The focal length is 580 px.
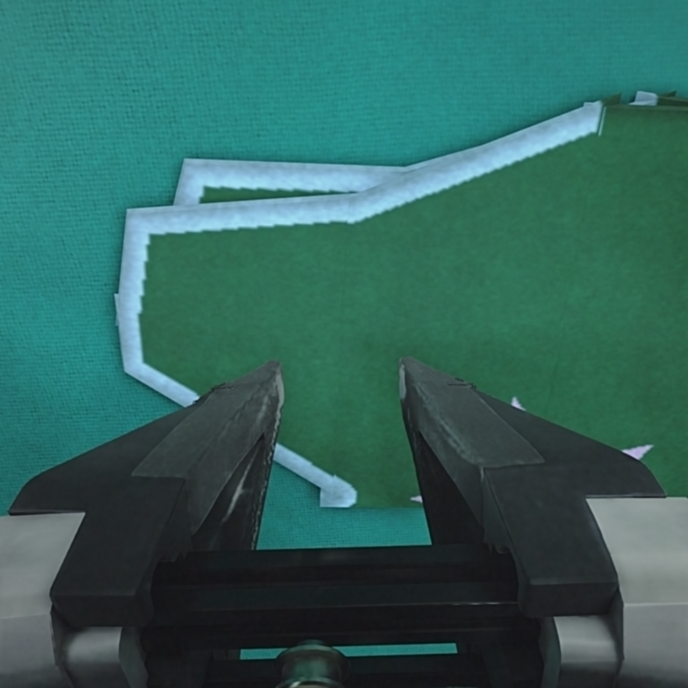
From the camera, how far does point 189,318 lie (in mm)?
194

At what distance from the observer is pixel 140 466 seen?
0.091 meters

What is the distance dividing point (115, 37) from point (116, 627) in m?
0.162

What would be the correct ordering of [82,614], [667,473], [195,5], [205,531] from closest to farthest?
[82,614] → [205,531] → [195,5] → [667,473]

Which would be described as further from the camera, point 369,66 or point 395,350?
point 395,350

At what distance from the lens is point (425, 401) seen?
0.126 metres

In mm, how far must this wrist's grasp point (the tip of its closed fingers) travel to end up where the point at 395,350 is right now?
45

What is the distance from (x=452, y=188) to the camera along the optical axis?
0.598 feet

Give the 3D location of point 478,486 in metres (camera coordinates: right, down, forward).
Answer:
(0.021, 0.022, 0.090)

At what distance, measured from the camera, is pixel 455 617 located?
8.6cm

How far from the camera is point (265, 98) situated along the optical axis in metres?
0.178

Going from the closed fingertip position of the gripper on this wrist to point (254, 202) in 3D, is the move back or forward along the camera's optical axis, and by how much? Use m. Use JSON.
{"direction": "forward", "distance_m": 0.020}

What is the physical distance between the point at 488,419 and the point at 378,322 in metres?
0.095

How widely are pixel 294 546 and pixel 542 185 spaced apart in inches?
6.70

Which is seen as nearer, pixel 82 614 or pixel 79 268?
pixel 82 614

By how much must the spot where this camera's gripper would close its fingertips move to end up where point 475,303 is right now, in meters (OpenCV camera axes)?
(0.045, -0.021, 0.035)

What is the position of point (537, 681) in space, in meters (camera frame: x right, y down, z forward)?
(0.027, 0.048, 0.082)

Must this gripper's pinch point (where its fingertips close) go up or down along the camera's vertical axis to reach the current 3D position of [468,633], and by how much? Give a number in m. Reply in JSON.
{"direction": "down", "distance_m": 0.035}

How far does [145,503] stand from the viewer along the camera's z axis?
0.272 feet

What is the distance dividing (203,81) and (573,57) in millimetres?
113

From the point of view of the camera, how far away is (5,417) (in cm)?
21.5

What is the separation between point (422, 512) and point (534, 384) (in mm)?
73

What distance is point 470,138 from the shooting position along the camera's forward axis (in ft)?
0.607

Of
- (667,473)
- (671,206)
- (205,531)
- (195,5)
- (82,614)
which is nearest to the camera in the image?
(82,614)

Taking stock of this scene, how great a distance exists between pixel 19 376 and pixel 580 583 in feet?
0.661

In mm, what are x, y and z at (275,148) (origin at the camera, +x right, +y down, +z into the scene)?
(-22, -62, 183)

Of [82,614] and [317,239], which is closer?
[82,614]
